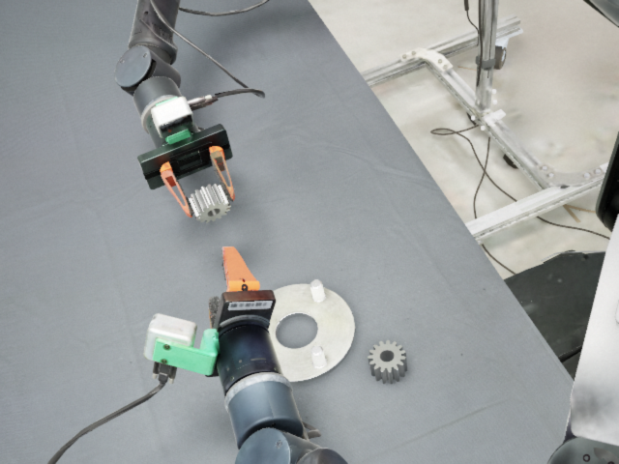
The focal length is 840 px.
Input: Which is nearer to the camera, would you say: the gear at (x=389, y=368) or the point at (x=299, y=235)?
Output: The gear at (x=389, y=368)
Input: From this vantage point, how far off is the point at (x=344, y=220)? Give it in millimetres.
Output: 1097 millimeters
Input: How far is the point at (x=542, y=317) from where the picture was taken? Give it in millimetres.
Output: 1661 millimeters
Input: Give me the depth of the point at (x=213, y=277). Give it in millimetres.
Output: 1066 millimeters
Input: How far does the point at (x=95, y=58) lie from the point of view of this shot? Give it in millimetres.
Output: 1426 millimeters
Input: I want to know how far the point at (x=369, y=300) is from the camera. Give it in millimetres.
Output: 1007 millimeters
